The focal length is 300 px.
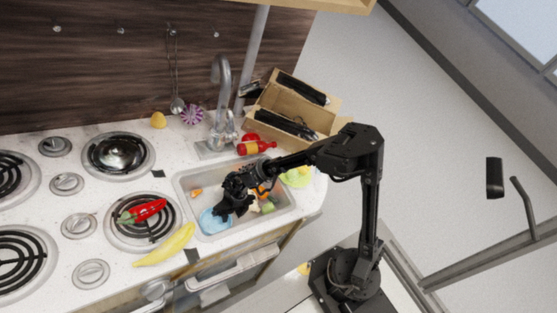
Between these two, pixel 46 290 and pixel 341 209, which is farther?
pixel 341 209

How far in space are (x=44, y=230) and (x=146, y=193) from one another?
16.9 cm

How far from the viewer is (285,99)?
868 millimetres

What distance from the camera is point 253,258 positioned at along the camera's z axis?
2.557 feet

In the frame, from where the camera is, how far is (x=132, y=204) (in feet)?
2.065

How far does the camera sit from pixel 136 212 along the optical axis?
0.591m

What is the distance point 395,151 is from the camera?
6.317ft

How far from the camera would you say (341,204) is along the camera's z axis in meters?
1.510

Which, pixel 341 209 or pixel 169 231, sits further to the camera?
pixel 341 209

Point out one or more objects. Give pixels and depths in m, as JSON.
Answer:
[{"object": "door handle", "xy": [191, 286], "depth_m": 0.701}, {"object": "small box", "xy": [269, 101], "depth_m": 0.892}]

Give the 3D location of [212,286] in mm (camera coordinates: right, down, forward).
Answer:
(-190, 392, 895)

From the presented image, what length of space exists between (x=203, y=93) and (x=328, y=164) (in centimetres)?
53.6

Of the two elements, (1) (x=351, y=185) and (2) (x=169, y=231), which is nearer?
(2) (x=169, y=231)

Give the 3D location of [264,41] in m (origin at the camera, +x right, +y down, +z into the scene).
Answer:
(-0.027, -0.285, 0.775)

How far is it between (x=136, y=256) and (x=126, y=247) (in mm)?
24

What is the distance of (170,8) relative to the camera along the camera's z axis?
615 millimetres

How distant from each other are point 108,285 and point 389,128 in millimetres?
1927

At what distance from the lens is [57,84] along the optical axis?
25.15 inches
